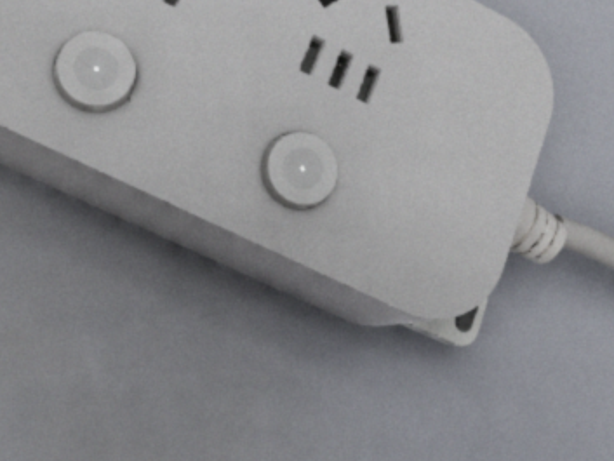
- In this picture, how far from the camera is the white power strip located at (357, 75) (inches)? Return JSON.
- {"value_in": 6.1}
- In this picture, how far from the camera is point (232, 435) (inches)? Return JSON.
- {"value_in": 6.7}
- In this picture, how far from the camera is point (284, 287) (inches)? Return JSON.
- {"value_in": 6.7}
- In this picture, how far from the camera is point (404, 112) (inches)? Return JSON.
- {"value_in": 6.2}
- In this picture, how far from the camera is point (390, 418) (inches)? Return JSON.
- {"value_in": 7.2}
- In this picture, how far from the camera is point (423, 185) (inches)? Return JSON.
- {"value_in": 6.2}
